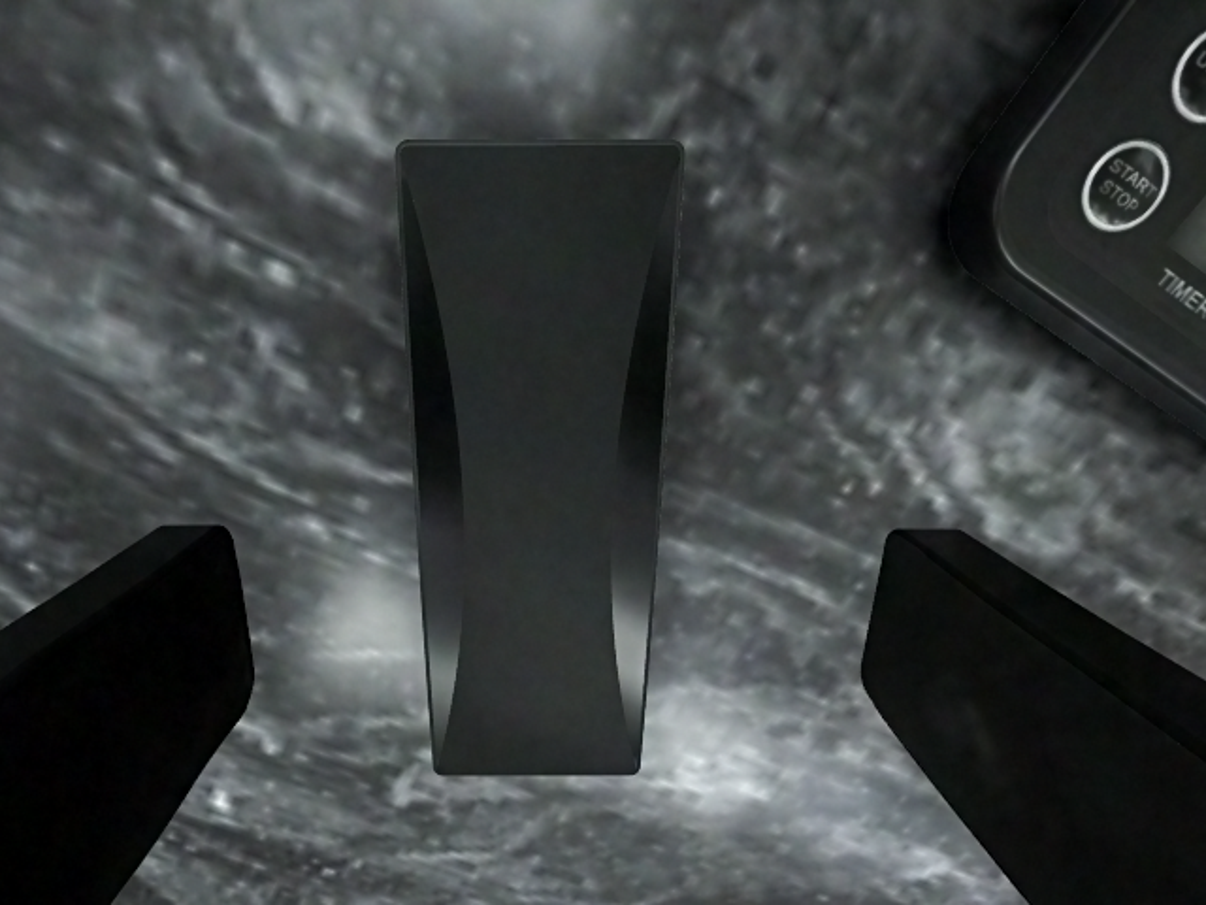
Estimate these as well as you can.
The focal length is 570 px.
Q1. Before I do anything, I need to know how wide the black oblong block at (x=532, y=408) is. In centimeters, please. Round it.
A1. 4

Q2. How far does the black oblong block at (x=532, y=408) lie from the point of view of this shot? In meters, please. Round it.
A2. 0.10

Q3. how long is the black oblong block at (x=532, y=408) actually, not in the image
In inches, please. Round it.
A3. 5

